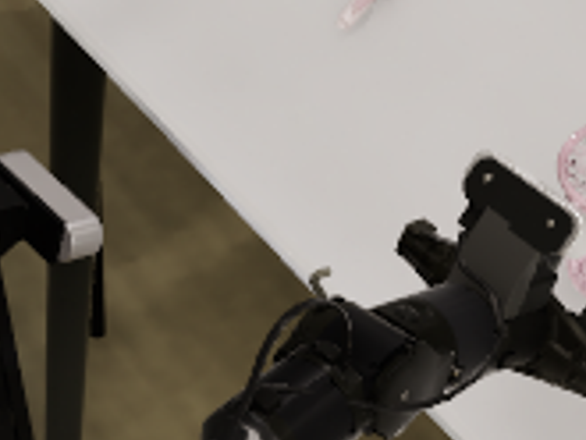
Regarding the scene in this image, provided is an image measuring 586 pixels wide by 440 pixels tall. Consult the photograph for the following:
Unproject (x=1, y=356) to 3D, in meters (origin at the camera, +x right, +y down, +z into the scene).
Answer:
(-0.172, 0.081, 2.164)

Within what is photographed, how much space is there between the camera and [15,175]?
2.115 metres

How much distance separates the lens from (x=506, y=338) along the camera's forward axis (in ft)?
6.545

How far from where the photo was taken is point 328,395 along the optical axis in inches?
74.34

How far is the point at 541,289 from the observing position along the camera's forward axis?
6.588ft

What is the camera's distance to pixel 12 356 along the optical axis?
2.169 metres

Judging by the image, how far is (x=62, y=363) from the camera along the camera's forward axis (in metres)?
3.158

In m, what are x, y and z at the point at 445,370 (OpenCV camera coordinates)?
(0.082, 0.081, 1.950)

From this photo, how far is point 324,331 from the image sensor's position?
1920mm

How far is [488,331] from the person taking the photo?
198.1cm

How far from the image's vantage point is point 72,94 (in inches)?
113.60
